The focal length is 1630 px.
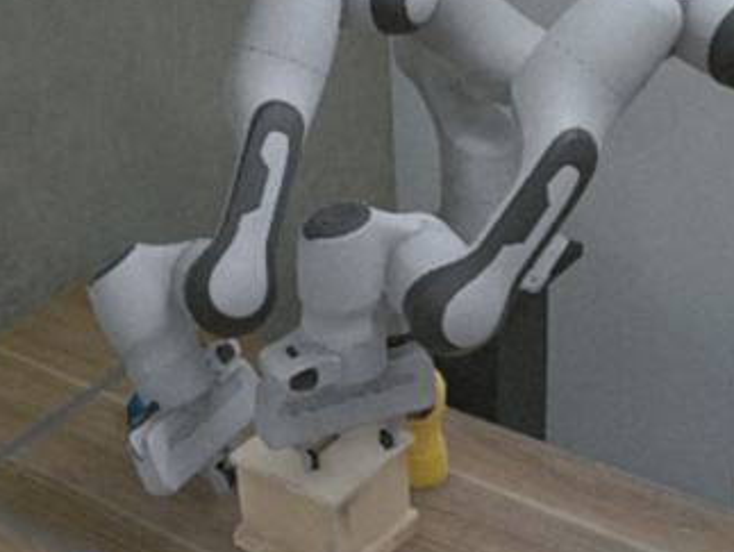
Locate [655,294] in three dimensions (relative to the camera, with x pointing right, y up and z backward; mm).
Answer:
(490, -31, -2831)

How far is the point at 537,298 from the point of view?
7.747 feet

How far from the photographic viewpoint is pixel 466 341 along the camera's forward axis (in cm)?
160.3

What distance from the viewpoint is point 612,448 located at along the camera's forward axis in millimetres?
3039

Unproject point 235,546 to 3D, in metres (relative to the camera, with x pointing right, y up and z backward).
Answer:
(-0.150, -0.308, -1.852)

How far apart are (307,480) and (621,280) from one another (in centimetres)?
123.8

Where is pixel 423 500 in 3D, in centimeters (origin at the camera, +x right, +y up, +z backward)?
(6.6, -26.2, -191.5)

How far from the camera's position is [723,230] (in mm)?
2698

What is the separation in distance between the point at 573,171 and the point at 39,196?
965 mm

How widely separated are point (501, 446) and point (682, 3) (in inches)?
24.18

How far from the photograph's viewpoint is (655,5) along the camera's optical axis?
1.607 m

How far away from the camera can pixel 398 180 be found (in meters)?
3.054

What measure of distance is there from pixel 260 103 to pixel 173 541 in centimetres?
51.4

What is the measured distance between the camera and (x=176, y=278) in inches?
70.16

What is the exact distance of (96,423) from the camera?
2.075m

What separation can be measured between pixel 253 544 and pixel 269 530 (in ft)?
0.111

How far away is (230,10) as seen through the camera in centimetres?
254.0
